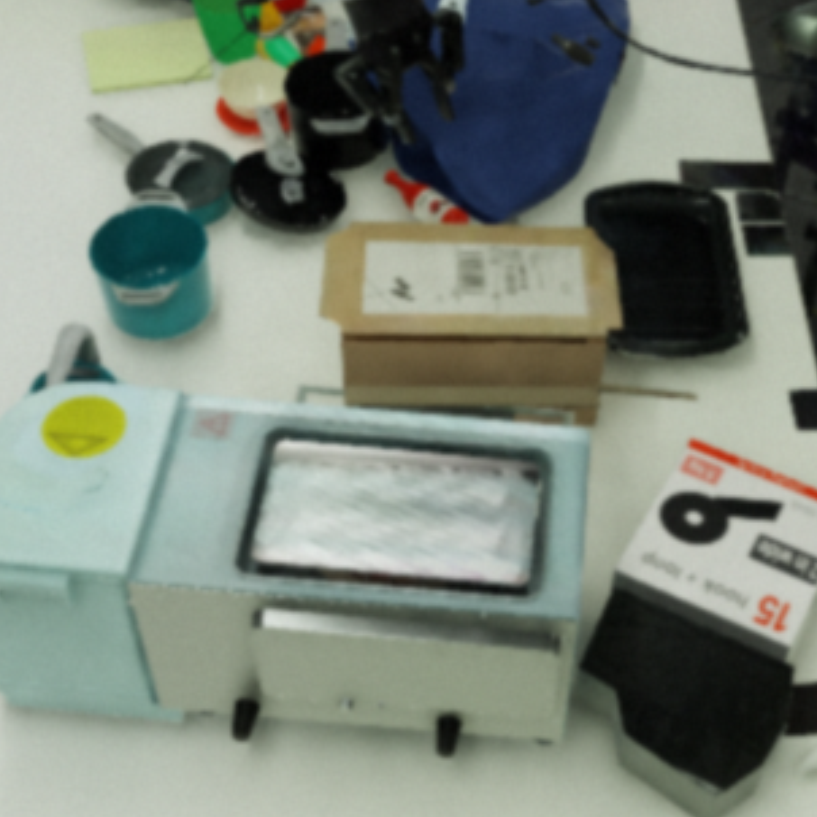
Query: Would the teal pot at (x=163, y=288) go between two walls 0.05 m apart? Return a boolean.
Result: False
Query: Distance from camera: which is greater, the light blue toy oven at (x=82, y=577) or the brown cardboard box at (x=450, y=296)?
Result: The brown cardboard box
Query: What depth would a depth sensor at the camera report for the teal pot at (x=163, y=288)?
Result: 1.43 m
